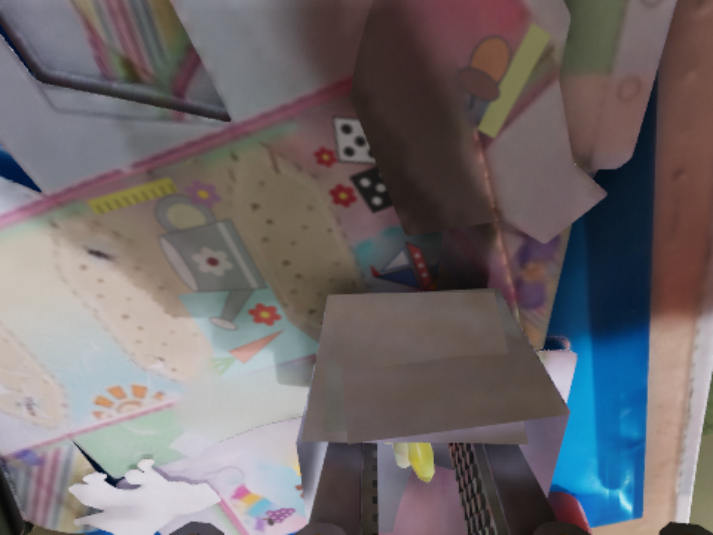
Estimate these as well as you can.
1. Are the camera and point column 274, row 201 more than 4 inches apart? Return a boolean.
True
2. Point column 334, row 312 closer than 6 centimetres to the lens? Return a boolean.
False
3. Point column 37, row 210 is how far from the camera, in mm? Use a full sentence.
Measured from the camera, point column 37, row 210 is 137 millimetres away.
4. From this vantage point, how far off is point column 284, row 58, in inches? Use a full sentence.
In camera coordinates, point column 284, row 58 has a depth of 4.5 inches.
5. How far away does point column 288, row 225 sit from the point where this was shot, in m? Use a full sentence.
From the lens, point column 288, row 225 is about 0.140 metres away.
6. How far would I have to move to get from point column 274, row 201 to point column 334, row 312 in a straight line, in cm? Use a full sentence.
Measured point to point, point column 274, row 201 and point column 334, row 312 are 3.4 centimetres apart.
